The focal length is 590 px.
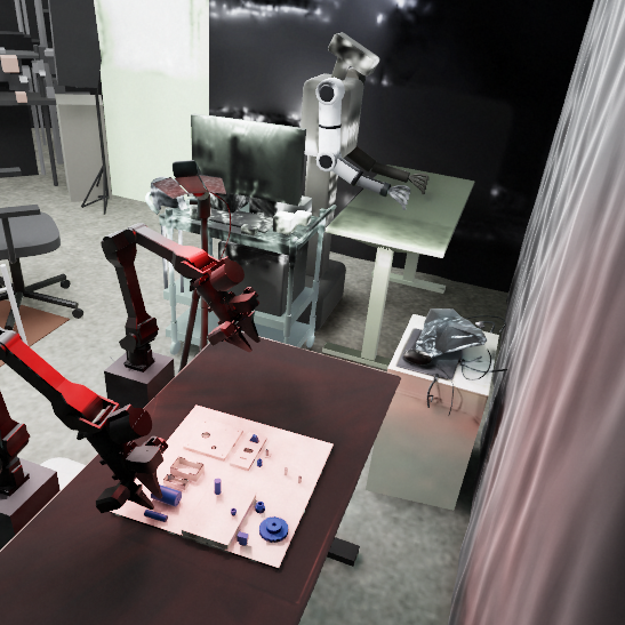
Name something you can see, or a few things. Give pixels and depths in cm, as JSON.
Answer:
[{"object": "crumpled bag", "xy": [440, 330], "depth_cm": 222.1}, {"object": "monitor", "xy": [275, 149], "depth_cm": 256.2}]

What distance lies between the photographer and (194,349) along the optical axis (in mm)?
3149

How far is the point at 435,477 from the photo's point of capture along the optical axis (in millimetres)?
2260

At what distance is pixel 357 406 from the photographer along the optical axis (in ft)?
5.41

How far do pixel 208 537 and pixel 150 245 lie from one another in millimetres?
705

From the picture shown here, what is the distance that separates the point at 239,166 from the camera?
265.9 cm

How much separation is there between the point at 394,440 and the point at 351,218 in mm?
1167

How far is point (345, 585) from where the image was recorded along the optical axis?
201.1 cm

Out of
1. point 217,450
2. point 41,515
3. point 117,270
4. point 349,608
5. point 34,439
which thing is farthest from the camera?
point 34,439

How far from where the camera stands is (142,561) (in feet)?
3.87

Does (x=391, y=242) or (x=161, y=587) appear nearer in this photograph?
(x=161, y=587)

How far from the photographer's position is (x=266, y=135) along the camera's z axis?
2.55m

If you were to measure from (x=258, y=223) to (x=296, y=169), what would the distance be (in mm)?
312

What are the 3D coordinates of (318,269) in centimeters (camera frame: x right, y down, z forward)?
(3.0, -21.9, 300.5)

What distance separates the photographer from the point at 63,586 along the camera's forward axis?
44.15 inches

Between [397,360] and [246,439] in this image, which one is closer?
[246,439]

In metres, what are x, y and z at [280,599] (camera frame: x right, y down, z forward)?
(-0.061, 0.548, 1.130)

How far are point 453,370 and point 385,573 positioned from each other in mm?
748
